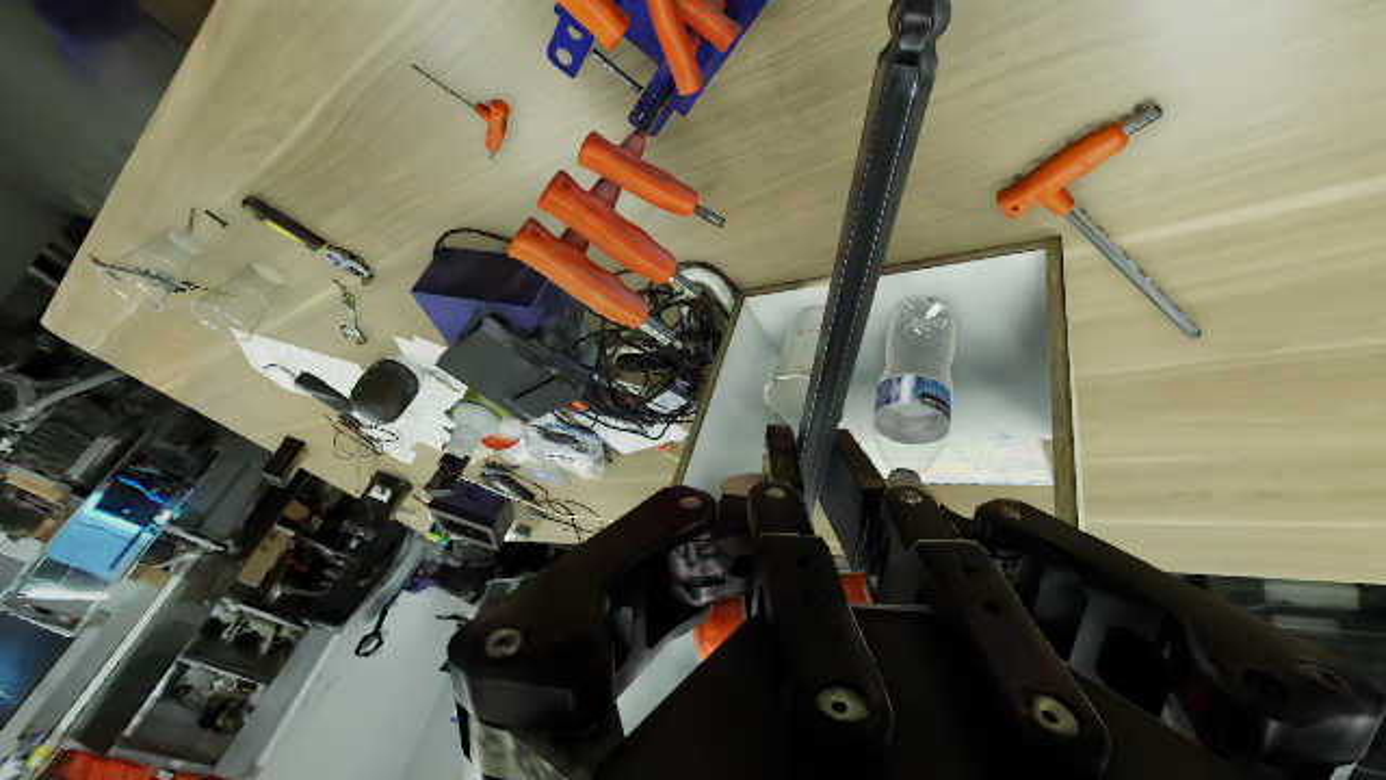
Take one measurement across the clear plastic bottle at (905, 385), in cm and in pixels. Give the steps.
Real span ≈ 6.3 cm
Edges: (877, 384), (952, 388)
Span in pixels = √((952 − 877)² + (388 − 384)²) = 75 px
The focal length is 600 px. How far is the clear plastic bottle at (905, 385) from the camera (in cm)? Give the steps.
Distance = focal length × real span ÷ span in pixels = 600 × 6.3 ÷ 75 = 50.4 cm
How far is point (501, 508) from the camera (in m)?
1.507
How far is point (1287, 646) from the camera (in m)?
0.088
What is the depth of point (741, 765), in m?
0.070
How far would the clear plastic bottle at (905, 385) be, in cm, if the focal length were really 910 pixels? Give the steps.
Distance = focal length × real span ÷ span in pixels = 910 × 6.3 ÷ 75 = 76.4 cm
